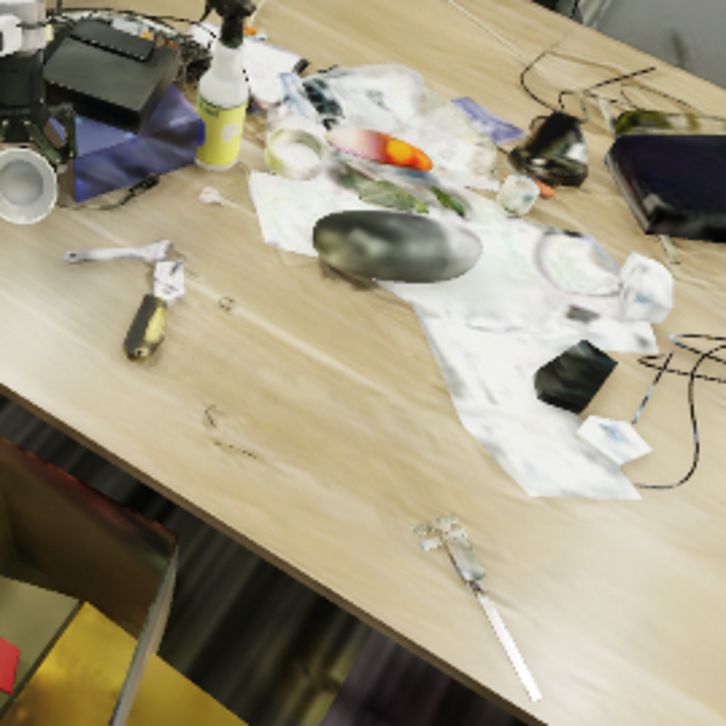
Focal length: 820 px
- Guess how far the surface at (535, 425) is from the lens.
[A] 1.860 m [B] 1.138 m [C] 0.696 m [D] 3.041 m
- B
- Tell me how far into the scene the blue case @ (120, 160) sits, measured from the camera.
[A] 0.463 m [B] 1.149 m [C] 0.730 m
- B
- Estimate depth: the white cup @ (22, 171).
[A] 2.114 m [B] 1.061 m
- B
